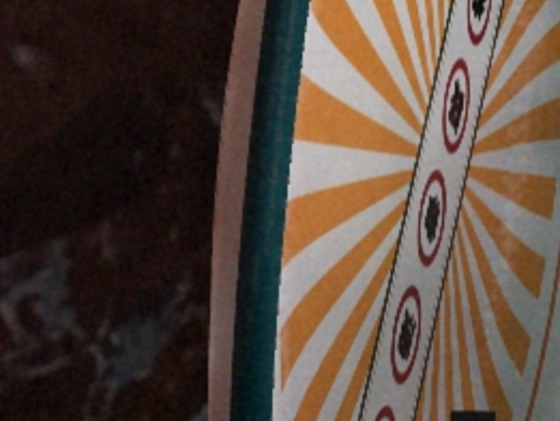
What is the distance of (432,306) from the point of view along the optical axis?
0.223 metres

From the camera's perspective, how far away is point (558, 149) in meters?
0.273

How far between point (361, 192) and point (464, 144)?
39 millimetres

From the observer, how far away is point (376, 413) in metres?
0.206

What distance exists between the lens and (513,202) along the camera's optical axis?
0.256 m

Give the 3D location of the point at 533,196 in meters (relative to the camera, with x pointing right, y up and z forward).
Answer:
(0.035, 0.002, 0.265)

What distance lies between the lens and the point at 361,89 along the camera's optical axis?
7.43 inches

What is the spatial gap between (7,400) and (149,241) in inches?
1.03

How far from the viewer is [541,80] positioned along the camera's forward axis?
26.2cm

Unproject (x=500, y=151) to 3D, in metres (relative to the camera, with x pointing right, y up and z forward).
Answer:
(0.029, 0.008, 0.246)

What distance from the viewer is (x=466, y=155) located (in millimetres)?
230

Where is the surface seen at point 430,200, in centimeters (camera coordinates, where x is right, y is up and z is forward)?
(1.7, 0.1, 21.7)

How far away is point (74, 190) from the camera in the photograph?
21.5 centimetres

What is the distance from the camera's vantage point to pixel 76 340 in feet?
0.724
